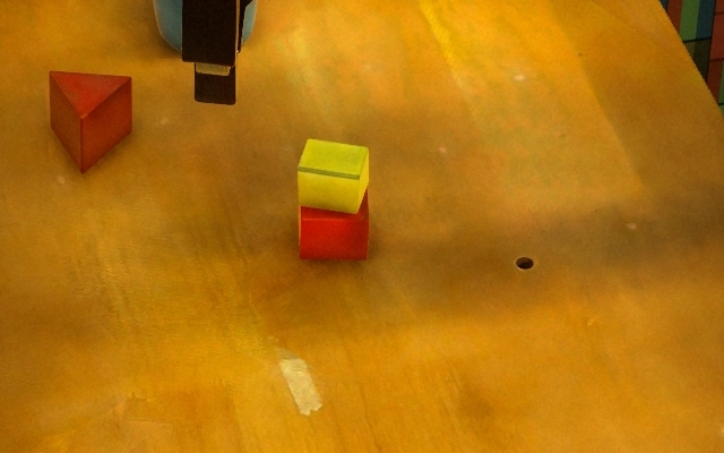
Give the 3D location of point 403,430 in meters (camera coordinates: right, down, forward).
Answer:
(0.021, 0.104, 1.479)

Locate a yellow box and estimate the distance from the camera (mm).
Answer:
(325, 171), 1538 mm

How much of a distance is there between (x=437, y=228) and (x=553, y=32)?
0.194m

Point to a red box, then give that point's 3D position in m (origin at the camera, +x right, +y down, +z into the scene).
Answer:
[319,227], at (-0.023, 0.000, 1.557)

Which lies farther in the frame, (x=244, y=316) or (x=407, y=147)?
(x=407, y=147)

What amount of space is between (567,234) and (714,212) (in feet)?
0.284

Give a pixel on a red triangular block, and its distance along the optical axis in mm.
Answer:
[101, 111], 1606 mm

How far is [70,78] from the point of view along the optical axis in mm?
1617

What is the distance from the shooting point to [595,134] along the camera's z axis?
1.663 meters

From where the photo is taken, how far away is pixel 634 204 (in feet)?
5.311

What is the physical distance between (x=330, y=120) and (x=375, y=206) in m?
0.078

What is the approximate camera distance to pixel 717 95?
2.318m

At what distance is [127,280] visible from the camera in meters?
1.556

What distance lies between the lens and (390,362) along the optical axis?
1.516 m

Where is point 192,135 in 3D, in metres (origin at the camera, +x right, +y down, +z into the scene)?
(-0.096, -0.052, 1.649)

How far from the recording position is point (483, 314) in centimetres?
154.7

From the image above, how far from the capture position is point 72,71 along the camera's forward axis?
5.537 feet

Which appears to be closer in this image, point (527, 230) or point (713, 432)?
point (713, 432)

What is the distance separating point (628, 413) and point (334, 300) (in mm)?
172

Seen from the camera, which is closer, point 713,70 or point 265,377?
point 265,377
